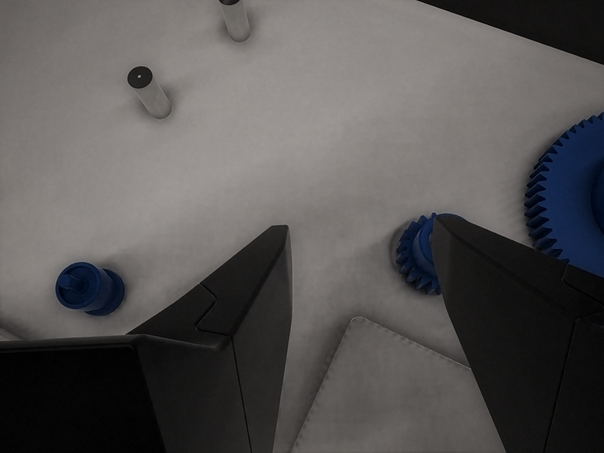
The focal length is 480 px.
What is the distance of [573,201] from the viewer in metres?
0.135

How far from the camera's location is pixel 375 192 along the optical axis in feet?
0.492

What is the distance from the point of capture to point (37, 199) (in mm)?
156

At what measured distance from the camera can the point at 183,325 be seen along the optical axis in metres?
0.063

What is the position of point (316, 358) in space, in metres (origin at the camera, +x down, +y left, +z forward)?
(0.038, -0.004, 0.137)

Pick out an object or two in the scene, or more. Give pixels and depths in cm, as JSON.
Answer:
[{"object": "blue grooved cylinder", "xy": [74, 281], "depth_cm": 12.6}]

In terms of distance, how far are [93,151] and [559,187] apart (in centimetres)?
14.7

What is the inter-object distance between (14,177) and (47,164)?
0.038ft

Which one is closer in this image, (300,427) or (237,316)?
(237,316)

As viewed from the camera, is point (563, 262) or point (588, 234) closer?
point (563, 262)

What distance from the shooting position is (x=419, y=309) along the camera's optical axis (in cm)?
13.9

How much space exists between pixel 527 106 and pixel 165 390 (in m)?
0.152

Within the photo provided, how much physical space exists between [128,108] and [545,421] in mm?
151

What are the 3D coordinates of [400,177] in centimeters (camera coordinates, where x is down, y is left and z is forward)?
(-1.5, -3.1, 15.1)

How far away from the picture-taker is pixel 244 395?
0.215 feet

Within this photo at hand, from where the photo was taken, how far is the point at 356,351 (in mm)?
123

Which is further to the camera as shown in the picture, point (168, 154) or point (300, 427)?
point (168, 154)

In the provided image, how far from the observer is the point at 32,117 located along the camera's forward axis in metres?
0.165
